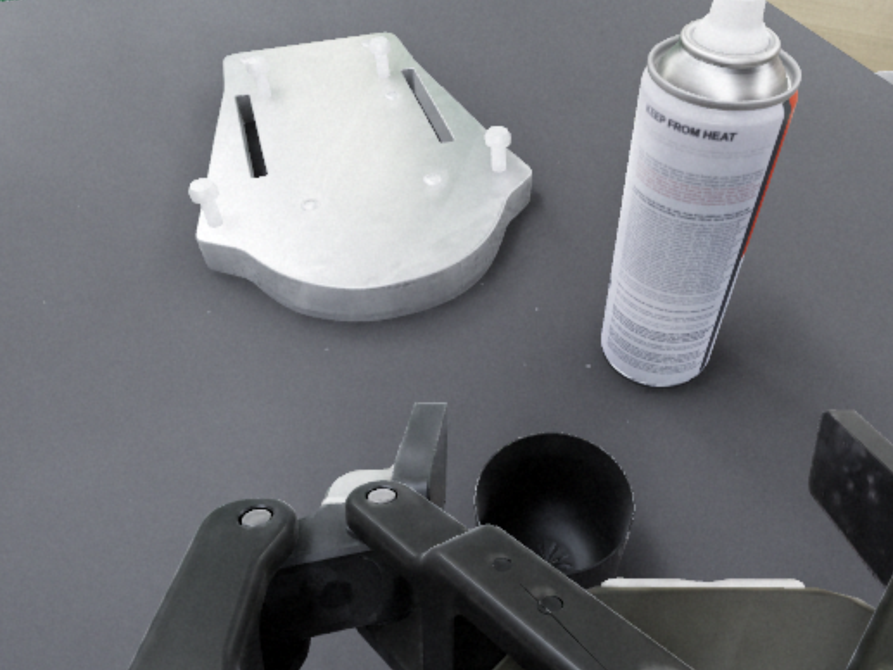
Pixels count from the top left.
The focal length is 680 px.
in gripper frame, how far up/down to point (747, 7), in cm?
up by 9.9 centimeters
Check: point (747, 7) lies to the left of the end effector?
no
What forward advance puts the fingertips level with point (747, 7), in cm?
roughly 7.8 centimeters
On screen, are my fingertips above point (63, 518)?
yes
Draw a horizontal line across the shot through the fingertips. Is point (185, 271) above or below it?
above
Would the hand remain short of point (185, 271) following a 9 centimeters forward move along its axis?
yes
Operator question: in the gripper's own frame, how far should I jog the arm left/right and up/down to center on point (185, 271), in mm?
left by 202 millimeters; down by 15 millimeters
